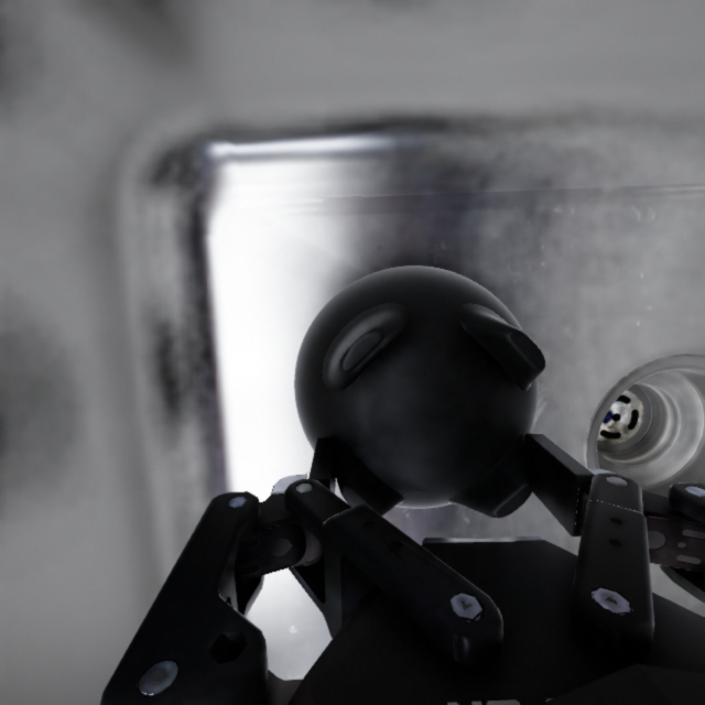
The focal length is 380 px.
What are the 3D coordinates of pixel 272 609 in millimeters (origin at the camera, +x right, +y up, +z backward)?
(-47, -151, -220)

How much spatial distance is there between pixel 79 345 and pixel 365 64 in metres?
0.145

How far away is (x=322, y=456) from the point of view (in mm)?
136

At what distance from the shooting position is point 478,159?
0.180 m

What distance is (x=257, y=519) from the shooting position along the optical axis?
4.01 inches

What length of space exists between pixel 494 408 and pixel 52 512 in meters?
0.158

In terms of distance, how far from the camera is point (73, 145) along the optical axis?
0.131 m

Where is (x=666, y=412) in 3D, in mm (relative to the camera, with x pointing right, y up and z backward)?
(211, -40, -252)

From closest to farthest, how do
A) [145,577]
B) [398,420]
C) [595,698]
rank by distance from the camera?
[595,698]
[398,420]
[145,577]

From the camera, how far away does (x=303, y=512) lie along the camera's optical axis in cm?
10.0

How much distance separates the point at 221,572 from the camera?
79 millimetres

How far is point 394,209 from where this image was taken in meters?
0.187

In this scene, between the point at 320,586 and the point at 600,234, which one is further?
the point at 600,234

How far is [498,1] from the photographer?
0.109 m

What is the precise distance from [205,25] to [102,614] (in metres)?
0.209

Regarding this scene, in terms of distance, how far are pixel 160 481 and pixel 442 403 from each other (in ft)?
0.468

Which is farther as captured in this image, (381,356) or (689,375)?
(689,375)

